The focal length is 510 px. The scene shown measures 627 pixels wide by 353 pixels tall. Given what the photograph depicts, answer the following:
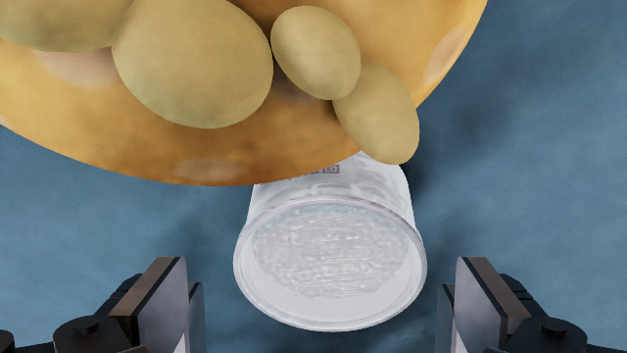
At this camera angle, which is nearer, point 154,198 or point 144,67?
point 144,67

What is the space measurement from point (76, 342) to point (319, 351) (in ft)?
0.549

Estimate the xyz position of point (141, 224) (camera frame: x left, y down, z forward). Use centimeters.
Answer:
(6.7, 1.9, 20.1)

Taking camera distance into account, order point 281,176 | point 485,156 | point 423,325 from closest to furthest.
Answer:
point 281,176
point 485,156
point 423,325

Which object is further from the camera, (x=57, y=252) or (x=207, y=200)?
(x=57, y=252)

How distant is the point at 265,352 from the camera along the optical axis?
252 millimetres

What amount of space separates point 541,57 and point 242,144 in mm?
119

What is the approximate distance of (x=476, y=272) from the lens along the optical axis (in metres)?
0.131

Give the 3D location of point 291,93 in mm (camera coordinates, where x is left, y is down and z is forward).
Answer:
(3, -10, 61)

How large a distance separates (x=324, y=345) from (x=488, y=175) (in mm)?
119

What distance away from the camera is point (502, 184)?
0.183 metres

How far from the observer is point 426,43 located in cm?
6.6

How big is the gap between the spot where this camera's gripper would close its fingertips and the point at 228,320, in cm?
10.1

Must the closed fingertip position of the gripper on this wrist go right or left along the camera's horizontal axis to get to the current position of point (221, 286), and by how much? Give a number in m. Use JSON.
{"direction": "left", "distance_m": 0.042}

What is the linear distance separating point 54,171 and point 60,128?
13.7cm

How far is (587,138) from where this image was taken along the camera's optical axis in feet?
0.556

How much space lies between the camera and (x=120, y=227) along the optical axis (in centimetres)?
20.3

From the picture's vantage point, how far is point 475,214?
0.191m

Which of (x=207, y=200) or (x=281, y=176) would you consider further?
(x=207, y=200)

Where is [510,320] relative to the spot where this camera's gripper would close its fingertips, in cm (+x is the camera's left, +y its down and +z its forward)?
(-4.0, -0.1, -4.3)

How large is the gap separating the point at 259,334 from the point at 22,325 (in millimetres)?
114

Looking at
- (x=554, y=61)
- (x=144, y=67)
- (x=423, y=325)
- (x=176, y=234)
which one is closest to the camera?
(x=144, y=67)

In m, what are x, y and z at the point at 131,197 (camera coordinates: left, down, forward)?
(0.068, 0.008, 0.193)

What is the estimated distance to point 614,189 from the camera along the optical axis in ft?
0.597

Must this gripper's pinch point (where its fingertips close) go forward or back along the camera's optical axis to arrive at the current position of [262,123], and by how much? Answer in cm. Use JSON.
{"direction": "back", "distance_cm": 8.8}

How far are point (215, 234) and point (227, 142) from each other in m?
0.143

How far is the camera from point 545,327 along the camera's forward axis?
99 millimetres
